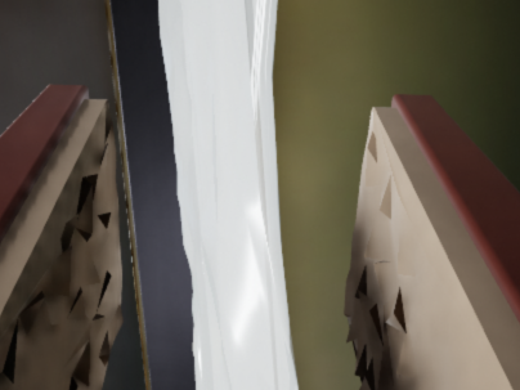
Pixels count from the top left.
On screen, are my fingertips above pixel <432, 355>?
Yes.

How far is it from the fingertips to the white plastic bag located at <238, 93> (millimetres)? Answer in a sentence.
Distance is 19 millimetres.

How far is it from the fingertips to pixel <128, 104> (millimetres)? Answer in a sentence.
Distance is 182 millimetres.

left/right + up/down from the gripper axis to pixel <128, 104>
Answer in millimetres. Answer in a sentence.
Shift 37 millimetres to the left and 49 millimetres down.

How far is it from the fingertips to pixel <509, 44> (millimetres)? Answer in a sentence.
Distance is 51 millimetres.

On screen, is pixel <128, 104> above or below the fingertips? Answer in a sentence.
Pixel <128, 104> appears above the fingertips in the picture.

